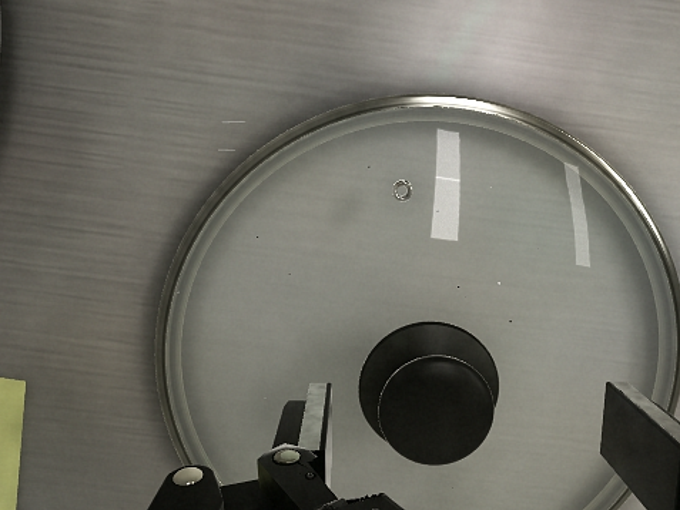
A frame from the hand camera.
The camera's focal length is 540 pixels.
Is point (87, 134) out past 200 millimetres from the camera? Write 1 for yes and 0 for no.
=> 1
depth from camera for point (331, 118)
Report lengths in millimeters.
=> approx. 226 millimetres
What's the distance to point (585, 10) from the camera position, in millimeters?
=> approx. 227 millimetres
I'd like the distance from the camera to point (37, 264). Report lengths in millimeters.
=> approx. 253 millimetres
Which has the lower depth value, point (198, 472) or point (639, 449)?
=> point (198, 472)
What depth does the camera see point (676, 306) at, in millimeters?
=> approx. 237 millimetres
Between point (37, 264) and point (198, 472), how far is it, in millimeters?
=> approx. 190 millimetres
